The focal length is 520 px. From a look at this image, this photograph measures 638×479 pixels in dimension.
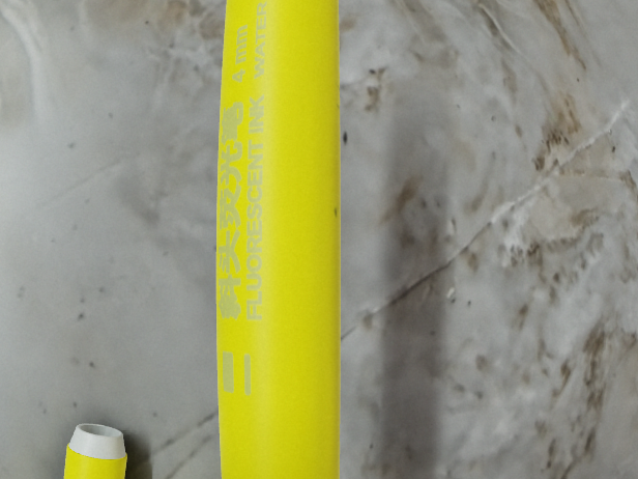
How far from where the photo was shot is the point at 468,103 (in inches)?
6.07

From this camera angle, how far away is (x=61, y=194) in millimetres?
125

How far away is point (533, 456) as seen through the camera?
0.140 meters

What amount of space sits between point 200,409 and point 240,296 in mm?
81

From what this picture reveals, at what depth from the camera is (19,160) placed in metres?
0.124

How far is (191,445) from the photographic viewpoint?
0.122 m

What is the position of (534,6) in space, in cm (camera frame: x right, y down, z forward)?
(7.9, -8.8, 16.8)

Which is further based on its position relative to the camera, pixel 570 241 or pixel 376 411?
pixel 570 241

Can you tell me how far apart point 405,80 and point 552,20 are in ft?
0.237

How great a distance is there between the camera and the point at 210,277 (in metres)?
0.130

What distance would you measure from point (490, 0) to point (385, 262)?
10.4cm

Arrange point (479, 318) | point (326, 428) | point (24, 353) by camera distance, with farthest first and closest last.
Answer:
point (479, 318) → point (24, 353) → point (326, 428)

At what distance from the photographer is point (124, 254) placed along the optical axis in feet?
0.415

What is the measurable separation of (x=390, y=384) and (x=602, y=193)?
3.94 inches

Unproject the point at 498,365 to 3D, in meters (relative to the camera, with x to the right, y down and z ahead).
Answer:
(0.053, 0.036, 0.142)

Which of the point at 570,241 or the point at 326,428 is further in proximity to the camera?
the point at 570,241

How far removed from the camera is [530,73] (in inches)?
6.37
